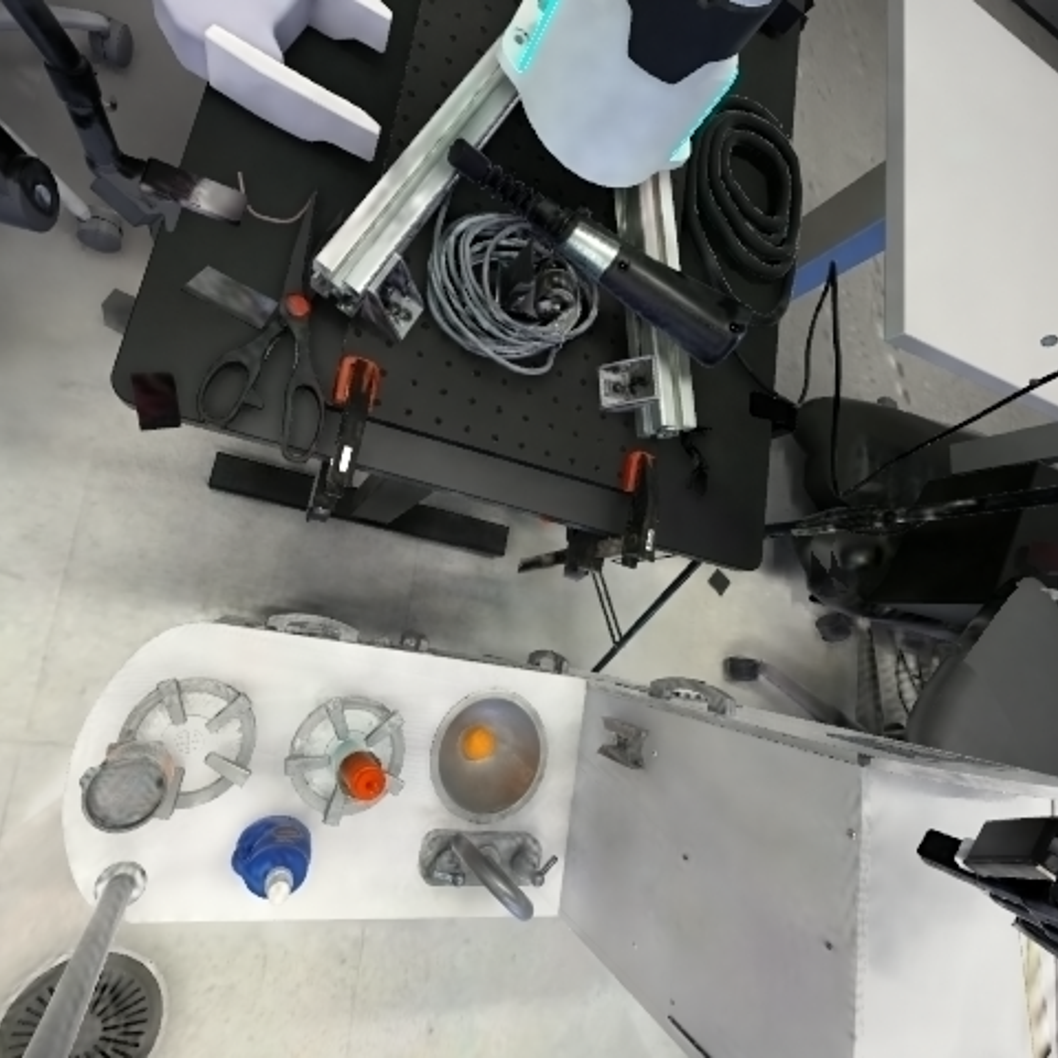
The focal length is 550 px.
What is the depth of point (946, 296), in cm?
67.5
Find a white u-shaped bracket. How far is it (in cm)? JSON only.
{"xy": [228, 47], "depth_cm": 38.7}
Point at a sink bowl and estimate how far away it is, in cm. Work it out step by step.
Pixel: (503, 779)
Edges: (489, 690), (489, 823)
Apparent size = 823 - 690 = 133 px
Real size ≈ 16.4 cm
Depth = focal length * real size / apparent size = 550 * 16.4 / 133 = 67.8 cm
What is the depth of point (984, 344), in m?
0.694
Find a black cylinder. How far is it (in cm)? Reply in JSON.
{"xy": [629, 276], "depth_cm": 44.9}
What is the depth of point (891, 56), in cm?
71.9
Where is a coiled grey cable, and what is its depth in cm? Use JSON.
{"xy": [538, 338], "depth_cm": 45.7}
